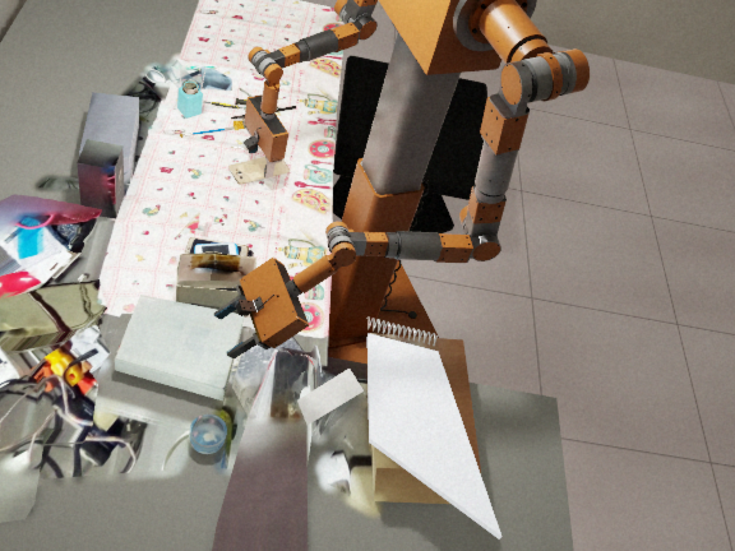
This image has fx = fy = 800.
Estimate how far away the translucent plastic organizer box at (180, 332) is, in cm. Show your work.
Physical size ≈ 19.2 cm
Endpoints: (167, 384), (188, 304)
Apparent size = √((188 - 167)² + (384 - 304)²) = 83 px
Depth = focal length · physical size / apparent size = 800 · 19.2 / 83 = 185.1 cm
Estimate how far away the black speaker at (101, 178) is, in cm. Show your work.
Physical size ≈ 10.8 cm
Endpoints: (79, 179), (123, 178)
Apparent size = √((123 - 79)² + (179 - 178)²) = 44 px
Depth = focal length · physical size / apparent size = 800 · 10.8 / 44 = 196.4 cm
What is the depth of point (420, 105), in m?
1.795
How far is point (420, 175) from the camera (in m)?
1.992
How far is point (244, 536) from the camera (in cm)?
151.6
